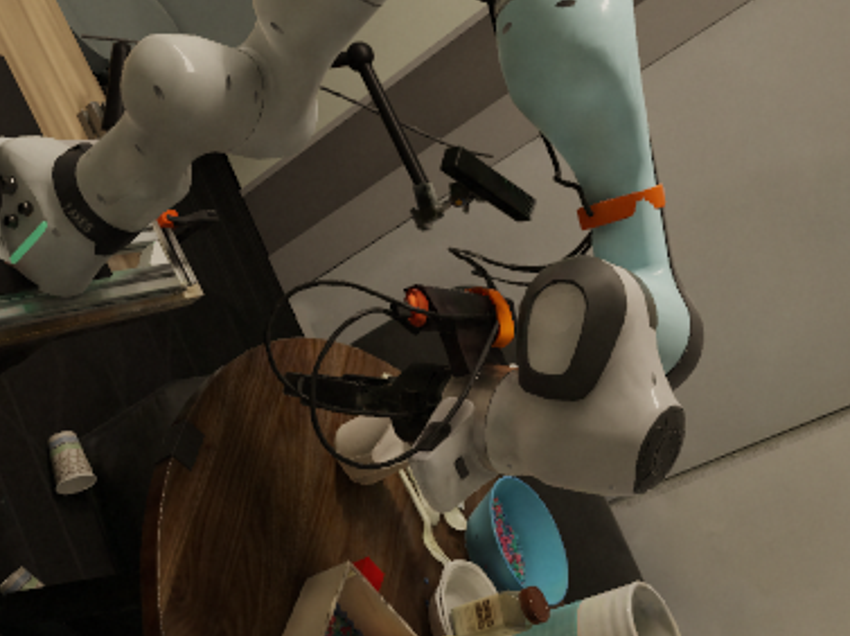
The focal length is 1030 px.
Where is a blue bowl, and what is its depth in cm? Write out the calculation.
Pixel: (528, 510)
Edges: (480, 500), (563, 598)
Size in the image = √((563 − 480)² + (598 − 500)²) = 128 px
True size ≈ 17.3 cm
Depth = focal length × true size ÷ size in the image = 1030 × 17.3 ÷ 128 = 139.2 cm
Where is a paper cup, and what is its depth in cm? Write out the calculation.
Pixel: (80, 479)
Edges: (66, 430), (77, 491)
Size in the image = √((77 − 66)² + (491 − 430)²) = 62 px
True size ≈ 13.6 cm
Depth = focal length × true size ÷ size in the image = 1030 × 13.6 ÷ 62 = 225.9 cm
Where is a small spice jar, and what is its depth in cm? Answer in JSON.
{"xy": [467, 621], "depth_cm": 121.9}
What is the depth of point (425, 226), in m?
1.51
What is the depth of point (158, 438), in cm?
211.8
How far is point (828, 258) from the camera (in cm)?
235.6
